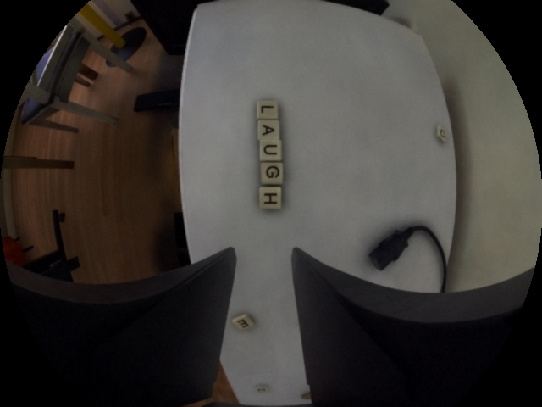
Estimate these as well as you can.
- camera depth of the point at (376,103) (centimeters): 16.1
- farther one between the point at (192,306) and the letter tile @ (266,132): letter tile @ (266,132)
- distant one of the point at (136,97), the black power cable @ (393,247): point at (136,97)
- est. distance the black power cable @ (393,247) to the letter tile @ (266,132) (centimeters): 16.6
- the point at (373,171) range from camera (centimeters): 16.9
